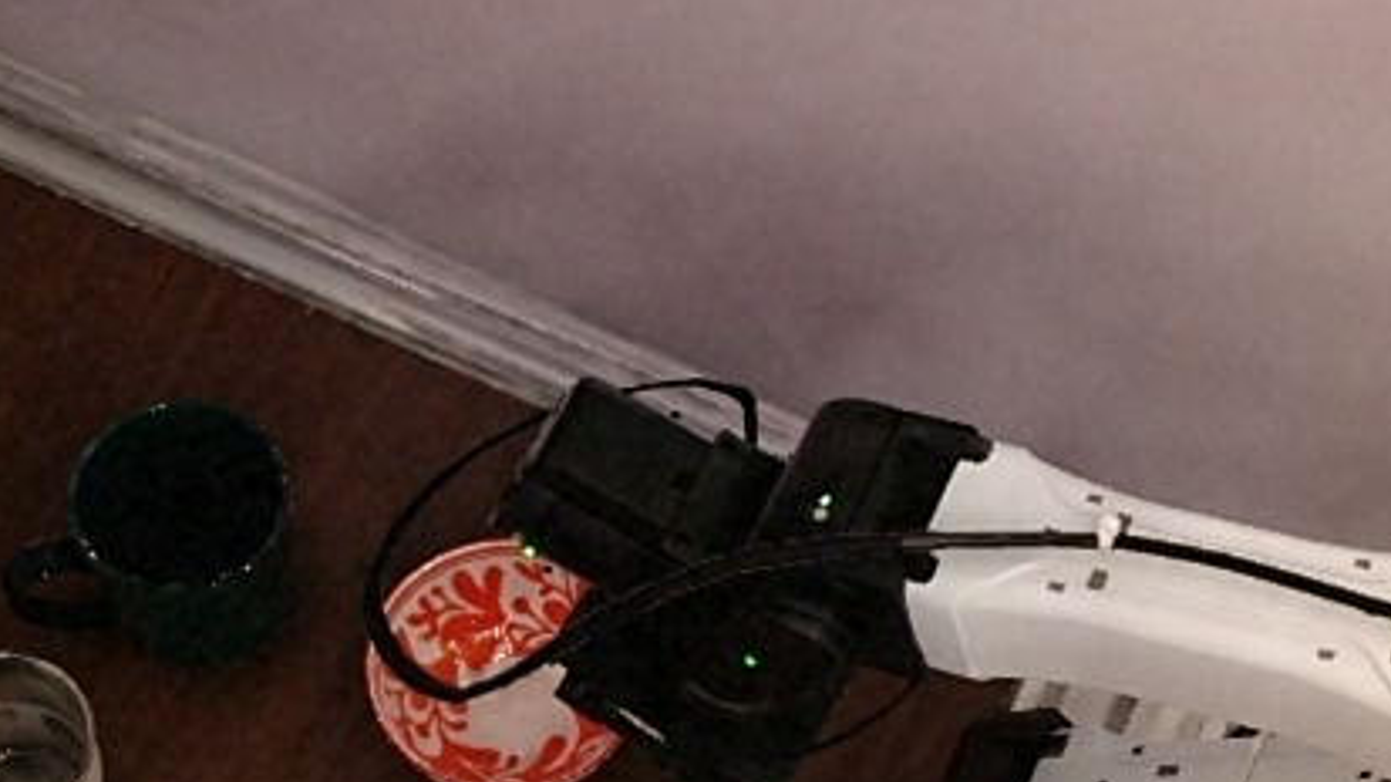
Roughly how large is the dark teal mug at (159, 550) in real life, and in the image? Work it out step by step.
True size ≈ 10.9 cm
Opposite edges: (131, 646), (204, 401)
Size in pixels = √((204 − 131)² + (646 − 401)²) = 256 px
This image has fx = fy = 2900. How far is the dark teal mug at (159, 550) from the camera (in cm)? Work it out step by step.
Depth = focal length × true size ÷ size in pixels = 2900 × 10.9 ÷ 256 = 123.5 cm
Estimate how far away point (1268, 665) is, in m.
0.86
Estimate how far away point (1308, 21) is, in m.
0.97
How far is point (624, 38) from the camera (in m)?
1.15
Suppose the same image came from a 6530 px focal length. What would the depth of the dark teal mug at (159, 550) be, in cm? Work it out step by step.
Depth = focal length × true size ÷ size in pixels = 6530 × 10.9 ÷ 256 = 278.0 cm
